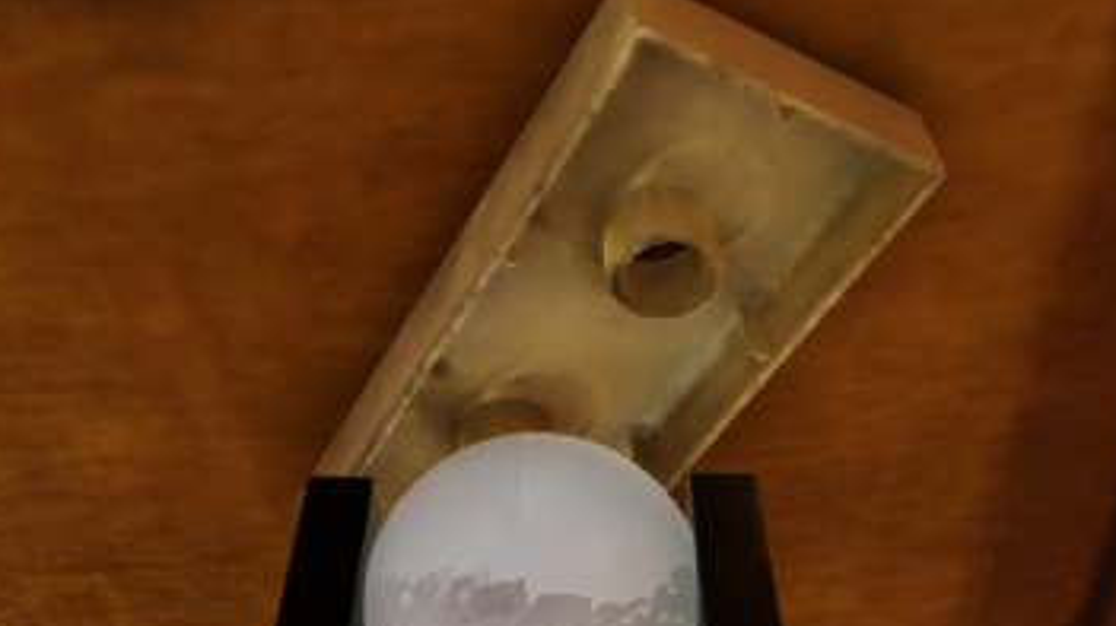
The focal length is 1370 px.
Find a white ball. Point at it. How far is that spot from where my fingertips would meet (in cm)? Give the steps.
Where the fingertips would meet: pixel (540, 535), depth ~ 15.4 cm
White ball: pixel (545, 544), depth ~ 12.7 cm
Forward = object depth - fingertip depth = 12.7 - 15.4 = -2.7 cm
Right of the fingertips ~ 0.1 cm
Down from the fingertips ~ -0.1 cm
Total distance = sqrt(forward**2 + right**2 + down**2) = sqrt((-2.7)**2 + 0.1**2 + (-0.1)**2) = 2.7 cm
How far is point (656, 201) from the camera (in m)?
0.152
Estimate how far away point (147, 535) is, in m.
0.196
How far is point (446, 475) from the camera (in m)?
0.136
